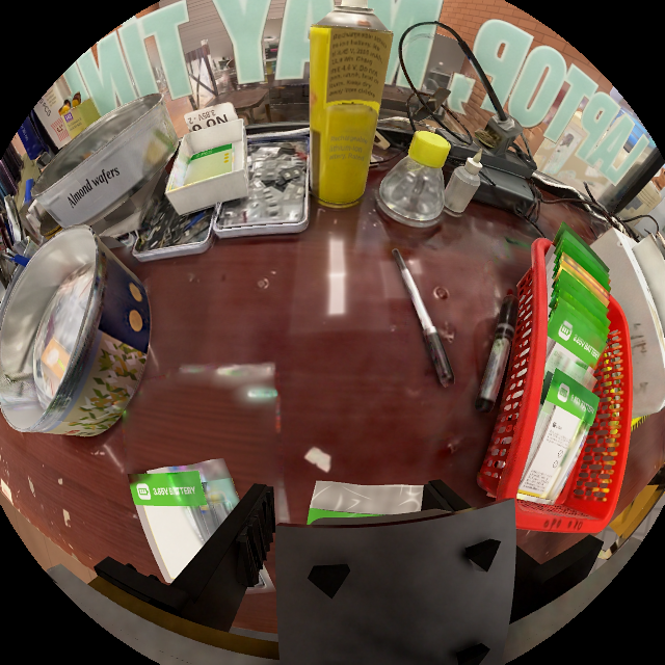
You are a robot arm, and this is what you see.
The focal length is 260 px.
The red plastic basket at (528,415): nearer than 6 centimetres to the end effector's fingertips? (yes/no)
No
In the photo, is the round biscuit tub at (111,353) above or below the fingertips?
Above
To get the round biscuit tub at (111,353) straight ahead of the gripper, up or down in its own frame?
up
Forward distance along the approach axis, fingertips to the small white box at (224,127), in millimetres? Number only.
106
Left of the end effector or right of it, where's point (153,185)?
left
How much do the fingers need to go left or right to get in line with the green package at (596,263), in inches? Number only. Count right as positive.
11.2
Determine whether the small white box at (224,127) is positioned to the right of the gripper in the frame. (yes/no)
No
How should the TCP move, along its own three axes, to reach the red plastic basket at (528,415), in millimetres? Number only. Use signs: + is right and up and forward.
[125, 35, 25]
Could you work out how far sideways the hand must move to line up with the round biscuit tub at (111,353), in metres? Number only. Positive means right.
-0.184
